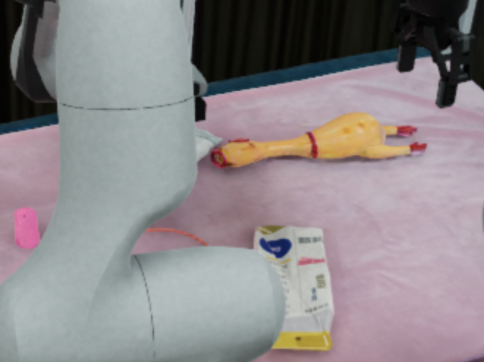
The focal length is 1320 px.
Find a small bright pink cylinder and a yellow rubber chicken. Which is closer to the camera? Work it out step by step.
Small bright pink cylinder: at (22, 216), depth ≈ 169.6 cm
Yellow rubber chicken: at (342, 131), depth ≈ 195.8 cm
Depths: 169.6 < 195.8
Closer: small bright pink cylinder
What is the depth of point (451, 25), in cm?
153.6
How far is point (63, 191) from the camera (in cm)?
107.3
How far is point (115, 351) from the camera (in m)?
1.080
